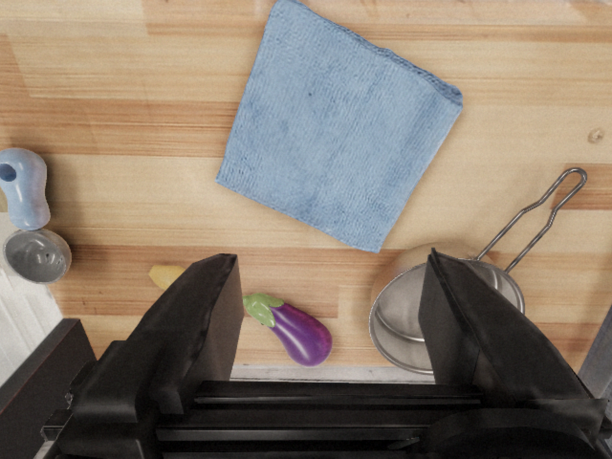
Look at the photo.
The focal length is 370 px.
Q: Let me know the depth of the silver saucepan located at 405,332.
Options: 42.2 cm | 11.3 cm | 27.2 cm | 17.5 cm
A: 27.2 cm
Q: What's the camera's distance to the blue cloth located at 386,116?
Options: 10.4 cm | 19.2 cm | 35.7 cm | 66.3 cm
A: 19.2 cm
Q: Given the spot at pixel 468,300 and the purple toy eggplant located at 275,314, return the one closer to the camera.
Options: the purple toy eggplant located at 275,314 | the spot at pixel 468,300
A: the spot at pixel 468,300
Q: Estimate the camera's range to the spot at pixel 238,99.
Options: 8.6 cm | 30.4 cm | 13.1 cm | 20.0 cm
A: 20.0 cm
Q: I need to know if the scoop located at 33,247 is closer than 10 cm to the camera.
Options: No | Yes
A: No
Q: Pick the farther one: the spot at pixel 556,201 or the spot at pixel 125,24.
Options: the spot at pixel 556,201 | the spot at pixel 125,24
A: the spot at pixel 556,201
